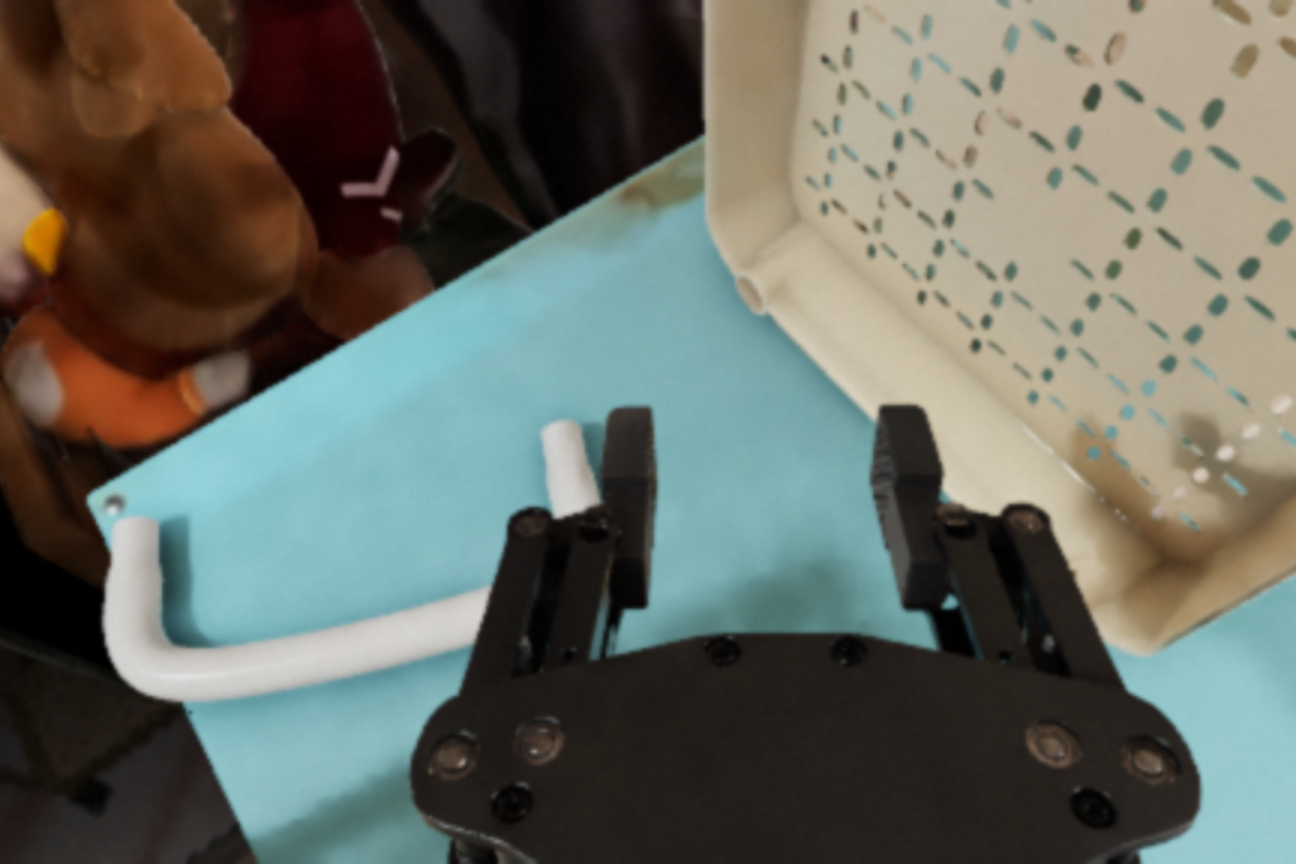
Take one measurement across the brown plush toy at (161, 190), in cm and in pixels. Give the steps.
True size ≈ 16.0 cm
Edges: (51, 296), (236, 120)
Size in the image = √((236 − 51)² + (296 − 120)²) = 255 px
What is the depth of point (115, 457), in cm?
59.5
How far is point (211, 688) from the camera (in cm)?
36.3
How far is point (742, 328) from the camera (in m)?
0.447
